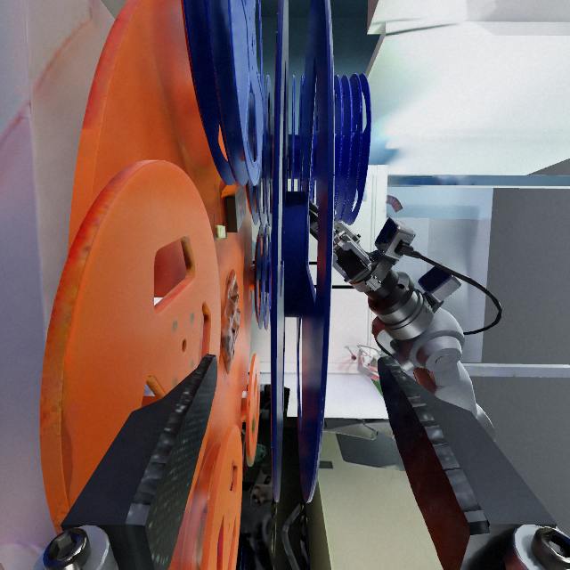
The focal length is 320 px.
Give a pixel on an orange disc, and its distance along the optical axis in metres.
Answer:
(213, 522), 0.367 metres

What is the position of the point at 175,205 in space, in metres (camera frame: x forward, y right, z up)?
(0.232, -0.080, 0.058)

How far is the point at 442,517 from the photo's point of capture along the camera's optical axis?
0.06 metres

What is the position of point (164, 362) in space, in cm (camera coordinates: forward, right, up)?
(21.5, -8.2, -5.2)

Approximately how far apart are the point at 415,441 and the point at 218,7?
1.157 ft

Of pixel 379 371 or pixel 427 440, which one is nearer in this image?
pixel 427 440

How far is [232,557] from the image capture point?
50.9 cm

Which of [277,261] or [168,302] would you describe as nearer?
[277,261]

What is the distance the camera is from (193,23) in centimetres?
26.4

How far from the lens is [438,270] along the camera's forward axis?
445mm

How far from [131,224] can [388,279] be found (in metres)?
0.33

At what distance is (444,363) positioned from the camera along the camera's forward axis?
45.6 cm

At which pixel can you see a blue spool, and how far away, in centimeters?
[343,176], 67.6 centimeters

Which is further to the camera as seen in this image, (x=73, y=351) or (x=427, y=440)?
(x=73, y=351)

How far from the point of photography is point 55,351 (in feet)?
0.39

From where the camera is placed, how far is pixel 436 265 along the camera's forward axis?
15.35 inches

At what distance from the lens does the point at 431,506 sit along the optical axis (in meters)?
0.07

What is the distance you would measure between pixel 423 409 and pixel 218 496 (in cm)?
41.4

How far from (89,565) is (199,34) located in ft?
1.18
